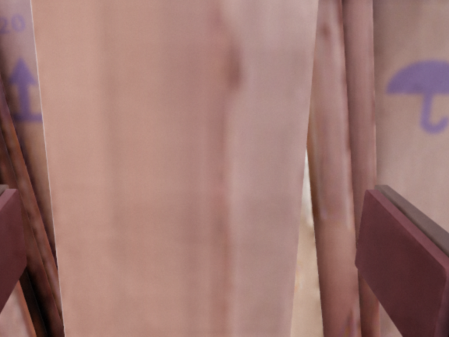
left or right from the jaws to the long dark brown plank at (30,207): left
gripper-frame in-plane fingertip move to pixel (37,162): left: 9 cm, down: 4 cm
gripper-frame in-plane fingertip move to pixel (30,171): left: 10 cm, down: 5 cm
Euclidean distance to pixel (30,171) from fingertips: 21 cm
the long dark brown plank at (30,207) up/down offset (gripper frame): down: 7 cm
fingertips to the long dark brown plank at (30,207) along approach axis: 16 cm
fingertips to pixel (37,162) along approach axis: 18 cm
